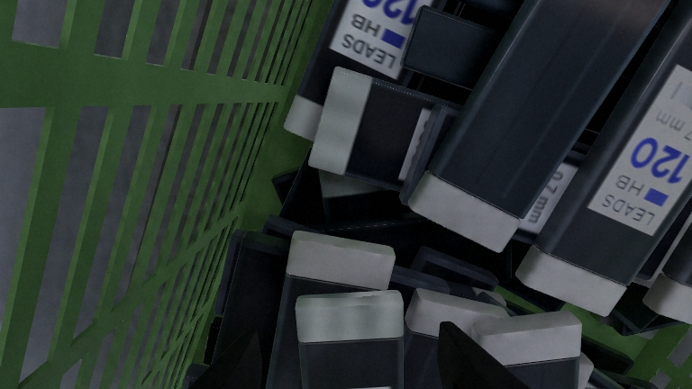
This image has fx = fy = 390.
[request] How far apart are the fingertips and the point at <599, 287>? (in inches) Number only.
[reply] 3.2
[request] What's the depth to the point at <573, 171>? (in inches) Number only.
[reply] 4.7
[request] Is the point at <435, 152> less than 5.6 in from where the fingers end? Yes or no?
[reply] Yes
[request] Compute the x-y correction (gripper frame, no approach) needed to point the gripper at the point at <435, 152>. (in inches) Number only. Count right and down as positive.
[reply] 1.0, -1.7
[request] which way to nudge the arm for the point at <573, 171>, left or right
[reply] right
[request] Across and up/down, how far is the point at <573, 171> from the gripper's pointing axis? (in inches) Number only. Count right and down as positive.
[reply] 2.7, -1.5
